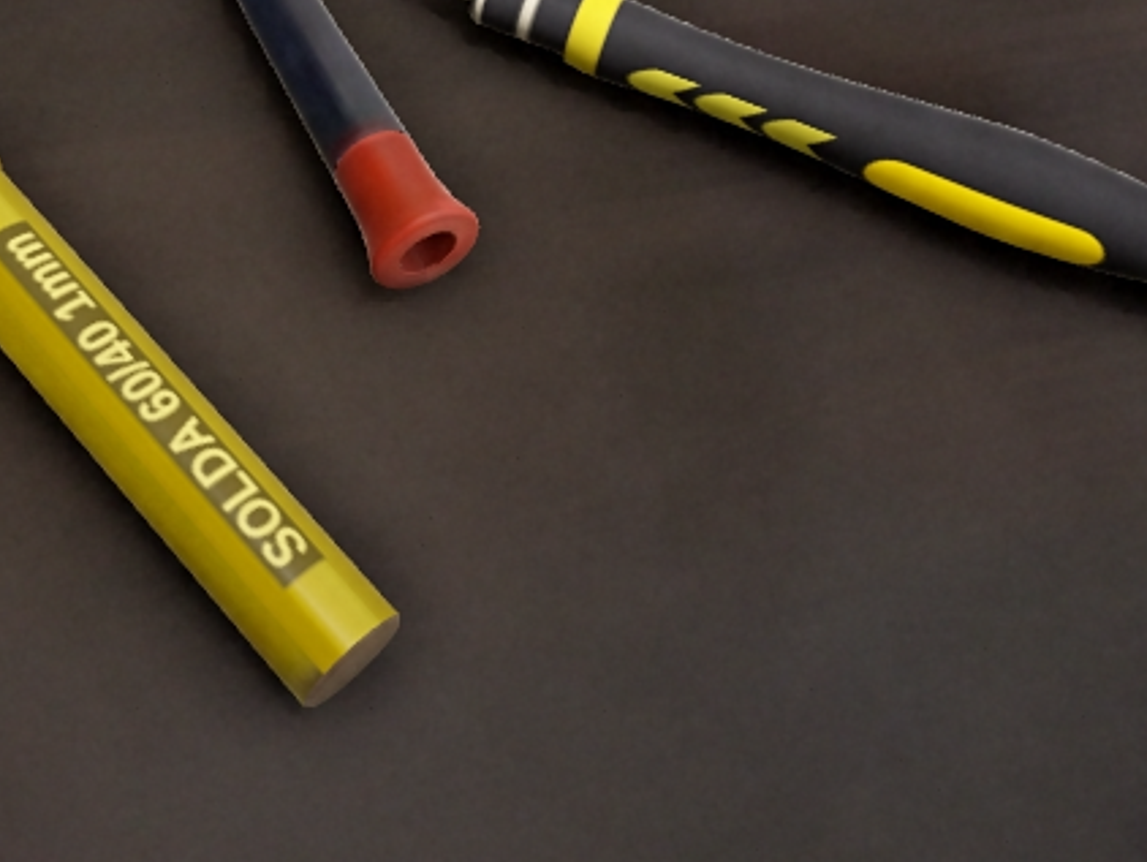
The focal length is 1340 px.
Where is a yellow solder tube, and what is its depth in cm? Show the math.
Location: (134, 392)
Endpoints: (98, 461), (190, 383)
Size in the image = √((190 − 98)² + (461 − 383)²) = 121 px
Real size ≈ 1.4 cm
Distance from the camera = focal length × real size ÷ size in the image = 1340 × 1.4 ÷ 121 = 15.5 cm
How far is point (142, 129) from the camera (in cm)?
19.8
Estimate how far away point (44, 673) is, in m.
0.157
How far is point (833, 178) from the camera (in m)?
0.210
